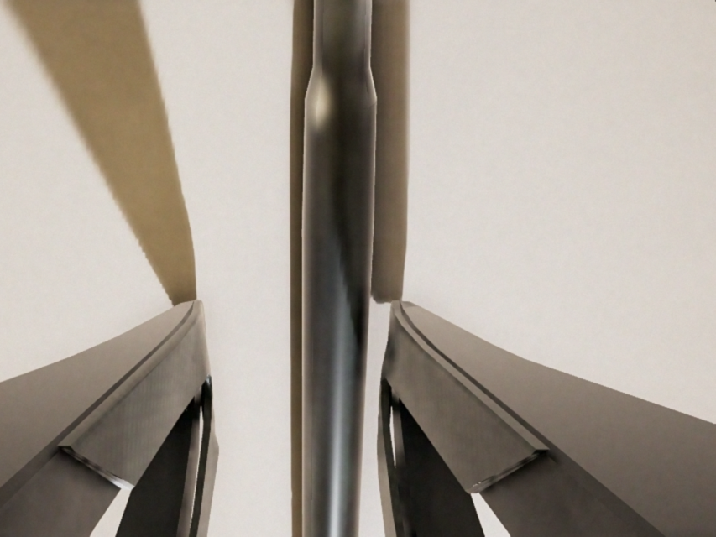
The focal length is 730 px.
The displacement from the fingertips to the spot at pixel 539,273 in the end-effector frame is 37 mm right, 8 mm up and 7 mm forward.
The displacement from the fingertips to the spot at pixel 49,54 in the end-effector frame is 32 mm left, 40 mm up and 8 mm forward.
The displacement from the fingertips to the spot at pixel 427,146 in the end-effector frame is 19 mm right, 28 mm up and 7 mm forward.
